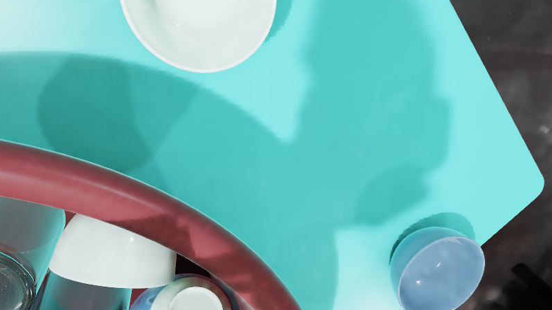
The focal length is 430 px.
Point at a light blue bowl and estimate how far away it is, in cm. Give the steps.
Location: (450, 266)
Edge pixels: (393, 291), (480, 247)
Size in the image = sqrt((480 - 393)^2 + (291 - 247)^2) = 97 px
Actual size ≈ 9.5 cm
Distance from the camera = focal length * actual size / size in the image = 430 * 9.5 / 97 = 42.1 cm
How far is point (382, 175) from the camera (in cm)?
40.1
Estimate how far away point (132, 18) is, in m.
0.228
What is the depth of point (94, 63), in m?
0.293
